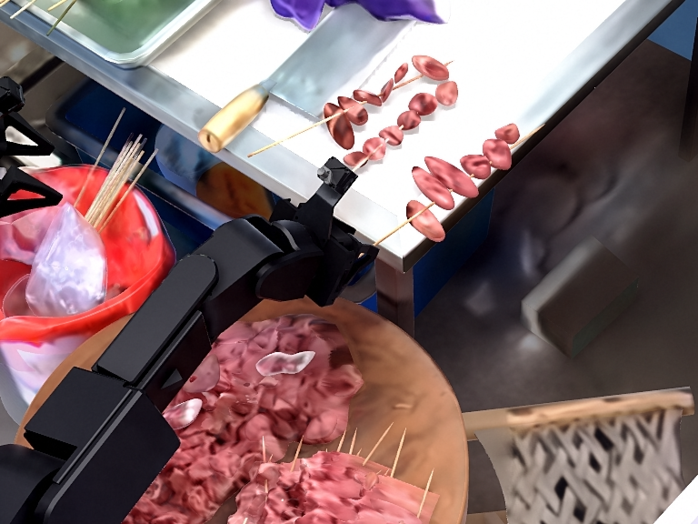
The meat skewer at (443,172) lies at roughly 2.07 m from the camera.
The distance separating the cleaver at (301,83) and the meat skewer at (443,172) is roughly 0.21 m.
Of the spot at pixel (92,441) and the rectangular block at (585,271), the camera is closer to the spot at pixel (92,441).
